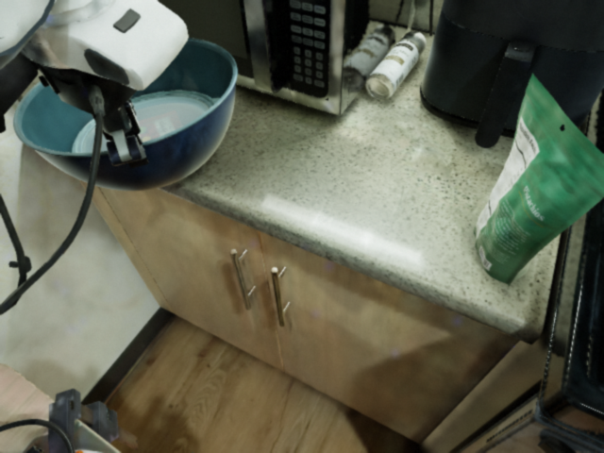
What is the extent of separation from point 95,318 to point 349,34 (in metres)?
0.953

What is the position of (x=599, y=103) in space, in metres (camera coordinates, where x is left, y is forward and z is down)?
(-0.462, 0.641, -0.191)

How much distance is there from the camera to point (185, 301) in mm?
1154

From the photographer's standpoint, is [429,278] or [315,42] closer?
[429,278]

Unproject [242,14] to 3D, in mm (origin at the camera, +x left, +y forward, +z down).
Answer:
(90, 622, -319)

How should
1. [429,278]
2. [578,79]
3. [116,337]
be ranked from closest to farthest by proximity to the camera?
[429,278] < [578,79] < [116,337]

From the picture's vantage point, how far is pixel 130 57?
0.932 feet

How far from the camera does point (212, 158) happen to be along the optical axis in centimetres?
65.7

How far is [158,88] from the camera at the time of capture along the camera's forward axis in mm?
689

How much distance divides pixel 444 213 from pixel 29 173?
0.747 metres

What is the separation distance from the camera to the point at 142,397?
1.272 metres

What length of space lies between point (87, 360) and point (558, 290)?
1139mm

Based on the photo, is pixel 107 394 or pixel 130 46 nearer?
pixel 130 46

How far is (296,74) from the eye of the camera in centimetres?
65.0

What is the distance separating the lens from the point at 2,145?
2.355 feet

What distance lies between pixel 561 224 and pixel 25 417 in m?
0.598

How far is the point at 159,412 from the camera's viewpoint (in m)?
1.243
